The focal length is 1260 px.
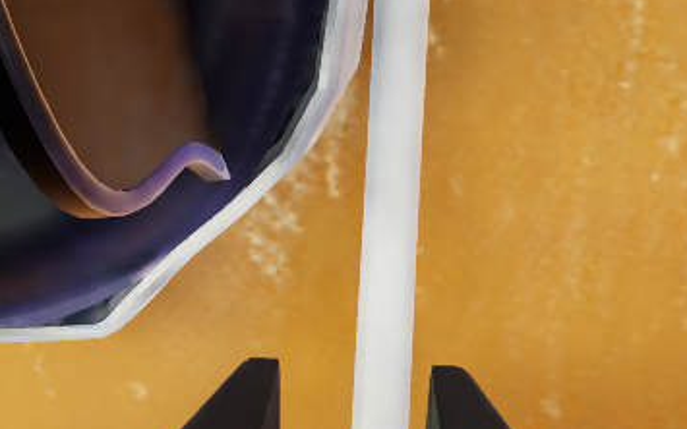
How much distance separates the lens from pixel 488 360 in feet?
0.73

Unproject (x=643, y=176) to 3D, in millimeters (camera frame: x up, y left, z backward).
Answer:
(6, -52, -218)

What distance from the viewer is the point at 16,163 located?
5.36 inches

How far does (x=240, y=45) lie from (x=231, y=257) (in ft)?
0.28

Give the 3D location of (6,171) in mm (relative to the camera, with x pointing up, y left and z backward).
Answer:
(5, 36, -136)

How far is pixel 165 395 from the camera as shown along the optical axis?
22.4 cm

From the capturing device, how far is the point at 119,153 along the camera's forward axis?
0.10 meters

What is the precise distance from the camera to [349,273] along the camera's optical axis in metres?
0.22

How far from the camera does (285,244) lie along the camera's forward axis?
8.69 inches

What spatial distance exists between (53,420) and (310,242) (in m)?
0.06

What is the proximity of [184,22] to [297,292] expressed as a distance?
0.315 ft

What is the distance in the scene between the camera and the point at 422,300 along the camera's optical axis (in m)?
0.22

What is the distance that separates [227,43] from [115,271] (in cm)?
3.3

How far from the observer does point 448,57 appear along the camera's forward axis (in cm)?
21.7

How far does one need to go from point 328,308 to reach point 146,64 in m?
0.11

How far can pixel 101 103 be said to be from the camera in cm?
9.7

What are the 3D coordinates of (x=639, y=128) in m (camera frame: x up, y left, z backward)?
(0.015, -0.051, -0.217)
